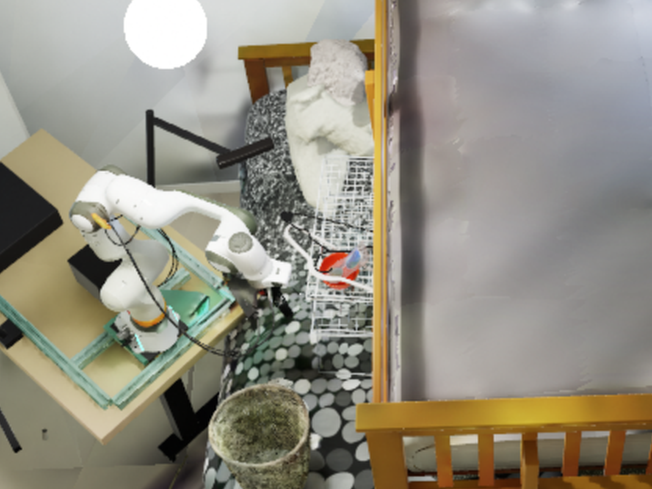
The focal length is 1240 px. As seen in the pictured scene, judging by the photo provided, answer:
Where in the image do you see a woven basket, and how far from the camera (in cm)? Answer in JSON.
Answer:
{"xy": [268, 469], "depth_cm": 342.6}

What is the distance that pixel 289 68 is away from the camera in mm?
4676

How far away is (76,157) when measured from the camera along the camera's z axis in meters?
4.584

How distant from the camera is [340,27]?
465.5 centimetres

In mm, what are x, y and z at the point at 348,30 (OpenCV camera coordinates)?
(86, -809, 4667)

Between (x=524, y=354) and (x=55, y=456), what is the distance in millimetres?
2486

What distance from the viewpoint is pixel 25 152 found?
15.170 ft

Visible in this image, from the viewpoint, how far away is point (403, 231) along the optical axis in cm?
311.3

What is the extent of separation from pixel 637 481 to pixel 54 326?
2.160m

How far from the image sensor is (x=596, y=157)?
313.9 centimetres

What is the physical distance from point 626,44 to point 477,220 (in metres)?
0.713

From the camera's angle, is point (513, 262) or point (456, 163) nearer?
point (513, 262)

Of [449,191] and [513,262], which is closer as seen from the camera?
[513,262]

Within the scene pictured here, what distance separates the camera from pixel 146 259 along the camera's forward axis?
369.3 centimetres

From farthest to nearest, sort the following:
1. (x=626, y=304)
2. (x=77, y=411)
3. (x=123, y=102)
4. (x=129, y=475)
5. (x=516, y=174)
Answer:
(x=123, y=102) > (x=129, y=475) > (x=77, y=411) > (x=516, y=174) > (x=626, y=304)

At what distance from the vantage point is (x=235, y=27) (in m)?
4.665

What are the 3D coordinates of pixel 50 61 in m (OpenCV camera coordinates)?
(-1.074, -0.713, 4.829)

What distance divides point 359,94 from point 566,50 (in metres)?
1.097
